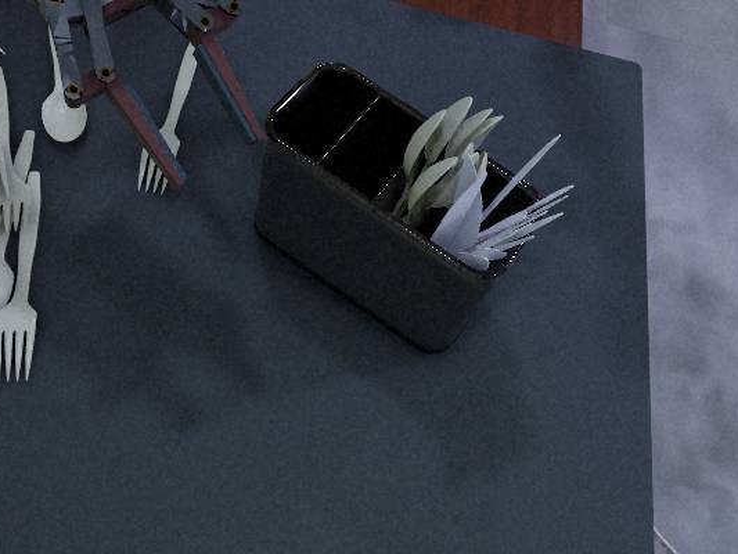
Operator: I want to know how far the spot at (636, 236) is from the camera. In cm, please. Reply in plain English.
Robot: About 69.0cm from the camera.
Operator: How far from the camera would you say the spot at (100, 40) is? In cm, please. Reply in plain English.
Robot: It's about 40.7cm away.
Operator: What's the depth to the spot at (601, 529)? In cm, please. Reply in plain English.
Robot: The spot at (601, 529) sits about 56.6cm away.
